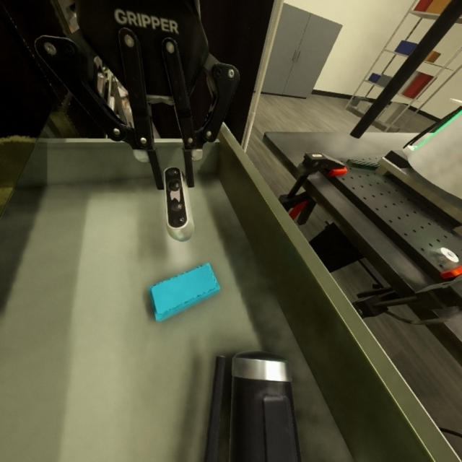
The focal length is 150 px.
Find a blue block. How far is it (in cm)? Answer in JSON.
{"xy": [201, 279], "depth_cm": 15.6}
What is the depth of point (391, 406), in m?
0.09
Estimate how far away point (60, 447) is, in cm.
10.2
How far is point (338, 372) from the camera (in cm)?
11.9
